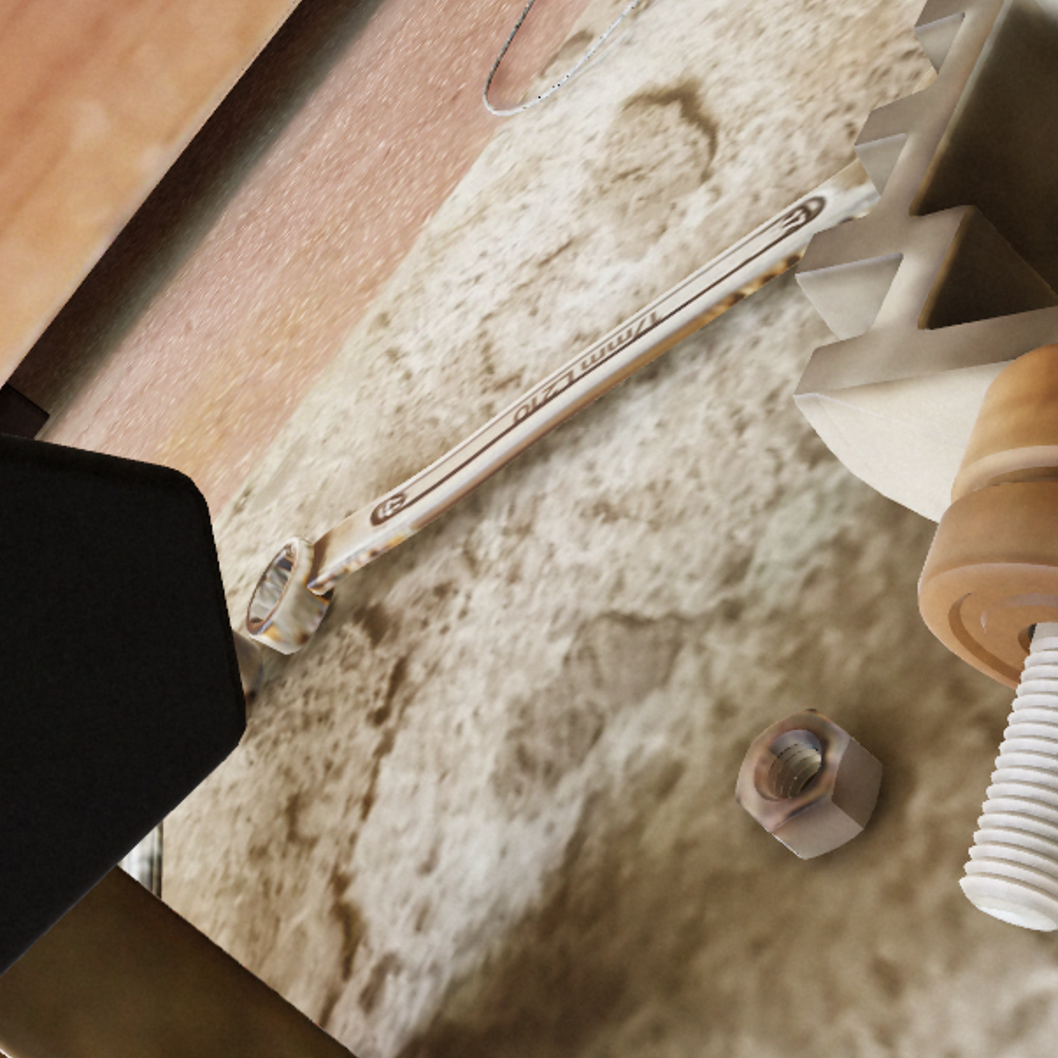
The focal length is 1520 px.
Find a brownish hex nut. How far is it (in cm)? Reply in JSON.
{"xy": [758, 786], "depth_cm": 20.6}
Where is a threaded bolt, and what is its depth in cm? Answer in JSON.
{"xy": [1027, 878], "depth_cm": 13.2}
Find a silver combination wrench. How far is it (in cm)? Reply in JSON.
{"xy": [457, 474], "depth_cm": 32.9}
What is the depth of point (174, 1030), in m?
0.185
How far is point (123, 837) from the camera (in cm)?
7.2
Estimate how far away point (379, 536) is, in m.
0.337
